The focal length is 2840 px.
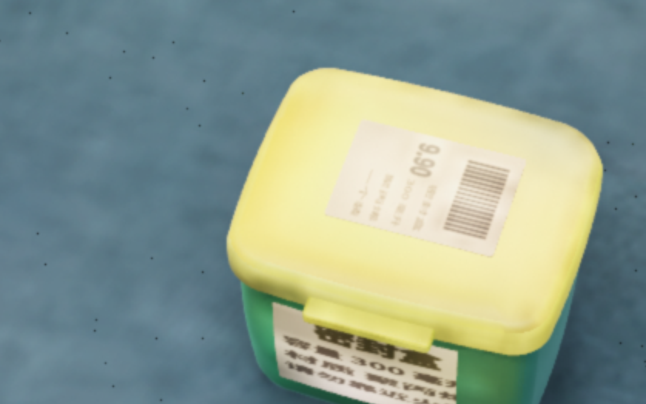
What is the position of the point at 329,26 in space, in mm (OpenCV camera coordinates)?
(2, -53, 870)

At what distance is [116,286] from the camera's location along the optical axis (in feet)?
2.675

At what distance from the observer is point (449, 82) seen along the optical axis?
0.856 metres

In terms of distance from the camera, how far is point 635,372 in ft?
2.607

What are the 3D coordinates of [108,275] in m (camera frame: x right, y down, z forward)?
(-0.062, 0.021, 0.817)

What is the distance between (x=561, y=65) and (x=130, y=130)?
0.132 m

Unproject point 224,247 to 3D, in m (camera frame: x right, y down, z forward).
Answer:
(-0.029, 0.013, 0.822)

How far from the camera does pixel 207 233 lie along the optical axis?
0.825 meters

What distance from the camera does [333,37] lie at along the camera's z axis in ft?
2.845

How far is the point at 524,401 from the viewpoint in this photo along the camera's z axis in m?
0.758

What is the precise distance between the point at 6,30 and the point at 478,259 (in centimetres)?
20.6

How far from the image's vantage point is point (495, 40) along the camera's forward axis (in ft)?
2.839

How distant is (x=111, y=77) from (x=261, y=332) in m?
0.128

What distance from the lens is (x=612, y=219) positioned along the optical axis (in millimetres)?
825

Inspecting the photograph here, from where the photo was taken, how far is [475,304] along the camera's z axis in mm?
727

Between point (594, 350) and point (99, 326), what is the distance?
0.461 ft
